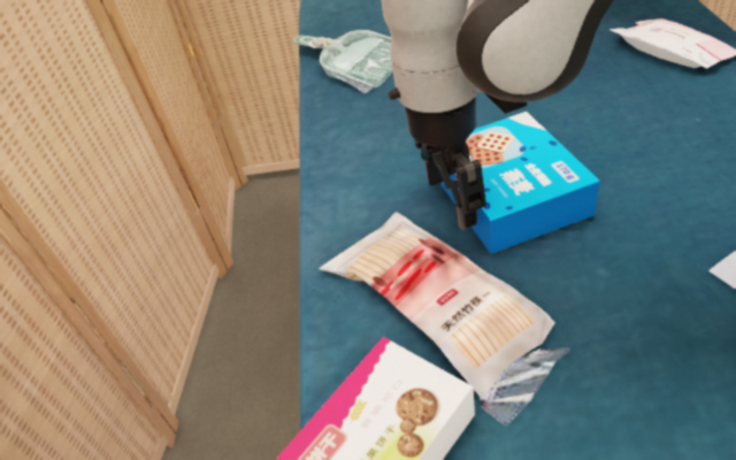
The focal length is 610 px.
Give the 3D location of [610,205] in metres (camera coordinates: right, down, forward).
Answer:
(0.293, -0.030, 0.740)

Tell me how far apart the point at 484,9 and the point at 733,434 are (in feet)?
1.354

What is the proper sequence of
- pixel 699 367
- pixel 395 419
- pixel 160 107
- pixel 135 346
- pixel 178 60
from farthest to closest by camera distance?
1. pixel 178 60
2. pixel 160 107
3. pixel 135 346
4. pixel 699 367
5. pixel 395 419

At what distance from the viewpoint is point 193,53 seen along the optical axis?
1.745 meters

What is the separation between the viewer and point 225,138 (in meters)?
1.950

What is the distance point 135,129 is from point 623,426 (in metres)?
1.176

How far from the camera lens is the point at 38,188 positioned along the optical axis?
3.387 ft

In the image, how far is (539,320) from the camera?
2.061 ft

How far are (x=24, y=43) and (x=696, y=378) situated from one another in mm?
1086

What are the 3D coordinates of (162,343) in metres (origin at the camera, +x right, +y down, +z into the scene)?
(-0.477, 0.263, 1.421)

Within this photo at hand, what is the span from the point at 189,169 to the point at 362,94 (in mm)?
720

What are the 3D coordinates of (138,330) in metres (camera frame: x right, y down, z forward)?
(-0.495, 0.217, 1.319)

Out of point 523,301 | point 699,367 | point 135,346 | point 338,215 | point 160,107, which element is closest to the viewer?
point 699,367

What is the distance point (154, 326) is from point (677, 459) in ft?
3.765

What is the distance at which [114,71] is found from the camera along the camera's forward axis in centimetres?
129.2

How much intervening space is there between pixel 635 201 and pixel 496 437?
0.355 m

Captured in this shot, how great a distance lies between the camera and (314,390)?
616 mm

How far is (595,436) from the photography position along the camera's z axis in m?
0.540

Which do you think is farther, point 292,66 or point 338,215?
point 292,66

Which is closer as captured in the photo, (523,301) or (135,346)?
(523,301)

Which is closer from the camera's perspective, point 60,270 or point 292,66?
point 60,270

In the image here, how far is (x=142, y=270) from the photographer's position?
4.430 feet

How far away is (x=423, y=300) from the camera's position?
653mm
